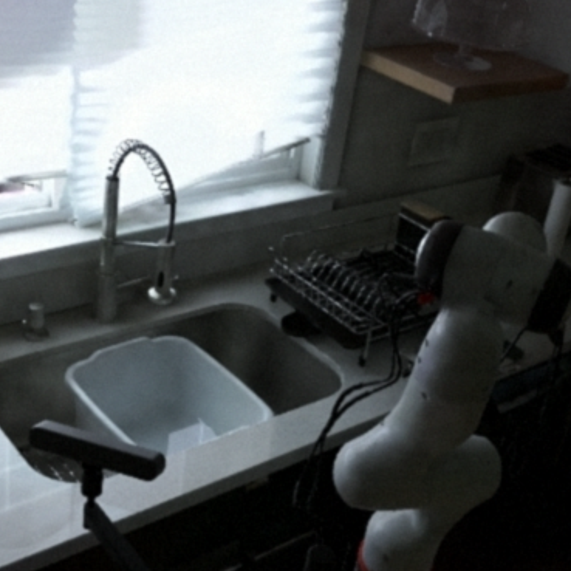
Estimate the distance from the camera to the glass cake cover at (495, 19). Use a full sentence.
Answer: The scene depth at the glass cake cover at (495, 19) is 6.9 ft.
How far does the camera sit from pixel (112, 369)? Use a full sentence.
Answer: Looking through the camera, pixel (112, 369) is about 6.6 ft away.
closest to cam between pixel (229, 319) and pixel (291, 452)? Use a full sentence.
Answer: Between pixel (229, 319) and pixel (291, 452), the lens is nearest to pixel (291, 452).
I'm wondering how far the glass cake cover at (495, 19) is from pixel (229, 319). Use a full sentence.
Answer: Pixel (229, 319) and the glass cake cover at (495, 19) are 3.0 ft apart.
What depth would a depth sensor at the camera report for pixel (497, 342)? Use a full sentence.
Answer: The image puts pixel (497, 342) at a depth of 4.0 ft.
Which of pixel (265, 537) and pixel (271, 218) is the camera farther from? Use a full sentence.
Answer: Of pixel (265, 537) and pixel (271, 218), the camera is farther from pixel (271, 218).
